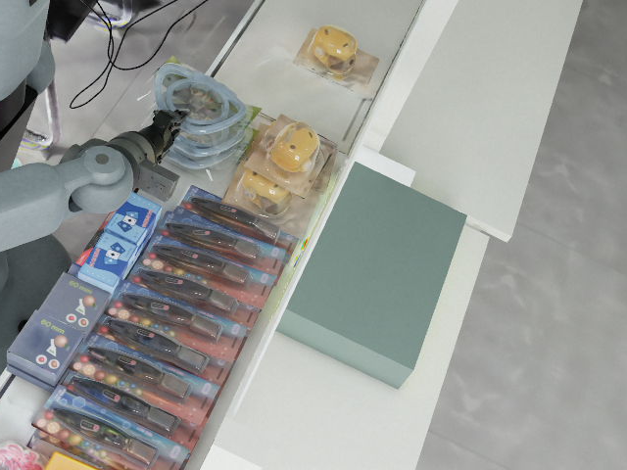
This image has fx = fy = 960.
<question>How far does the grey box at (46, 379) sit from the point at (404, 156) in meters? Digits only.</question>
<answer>0.86</answer>
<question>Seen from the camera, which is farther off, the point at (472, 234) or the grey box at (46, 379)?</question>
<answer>point at (472, 234)</answer>
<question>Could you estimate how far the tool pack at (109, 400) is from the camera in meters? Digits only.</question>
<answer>1.40</answer>
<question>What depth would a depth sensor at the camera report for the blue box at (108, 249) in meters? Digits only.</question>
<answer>1.52</answer>
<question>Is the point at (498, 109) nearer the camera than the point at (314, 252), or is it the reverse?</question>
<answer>point at (314, 252)</answer>
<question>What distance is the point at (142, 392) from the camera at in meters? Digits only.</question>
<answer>1.44</answer>
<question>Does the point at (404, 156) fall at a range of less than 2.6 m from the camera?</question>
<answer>Yes.</answer>
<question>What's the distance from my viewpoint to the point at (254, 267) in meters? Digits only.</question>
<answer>1.62</answer>
